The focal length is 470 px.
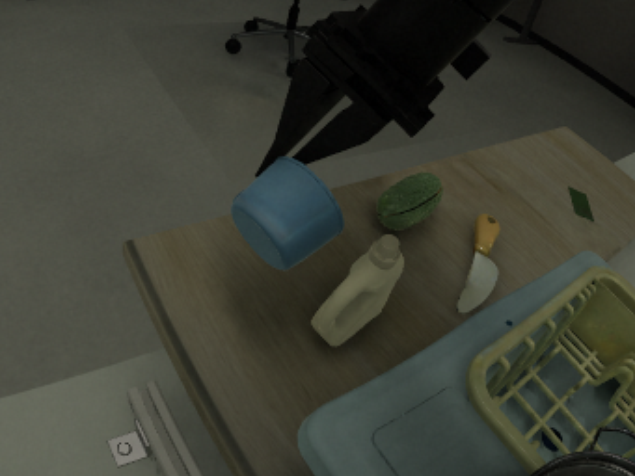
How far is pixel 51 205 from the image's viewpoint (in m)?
1.315

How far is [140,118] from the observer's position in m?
1.757

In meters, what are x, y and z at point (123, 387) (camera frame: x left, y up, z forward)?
(0.121, -0.096, 0.270)

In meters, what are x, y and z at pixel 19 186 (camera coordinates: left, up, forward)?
(0.979, 0.152, 1.330)

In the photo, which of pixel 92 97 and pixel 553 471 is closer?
pixel 553 471

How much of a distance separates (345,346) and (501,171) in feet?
1.153

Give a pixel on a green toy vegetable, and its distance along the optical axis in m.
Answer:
(399, 211), 0.396 m

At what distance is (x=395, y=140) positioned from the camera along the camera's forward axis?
6.827 feet

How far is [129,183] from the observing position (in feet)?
4.840

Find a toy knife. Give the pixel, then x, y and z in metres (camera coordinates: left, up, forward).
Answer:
(483, 237), at (-0.155, -0.001, 0.424)

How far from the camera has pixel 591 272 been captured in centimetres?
29.0

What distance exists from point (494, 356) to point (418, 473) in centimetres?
7.6

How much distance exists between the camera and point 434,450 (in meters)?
0.184

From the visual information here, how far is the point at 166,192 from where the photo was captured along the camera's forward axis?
1487mm

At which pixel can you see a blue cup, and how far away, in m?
(300,211), 0.250 m

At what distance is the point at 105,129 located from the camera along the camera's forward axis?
1652 millimetres

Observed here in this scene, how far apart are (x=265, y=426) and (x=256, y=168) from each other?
58.43 inches

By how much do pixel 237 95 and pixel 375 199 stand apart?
5.781 ft

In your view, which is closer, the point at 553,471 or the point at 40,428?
the point at 553,471

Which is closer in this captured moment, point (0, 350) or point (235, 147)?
point (0, 350)
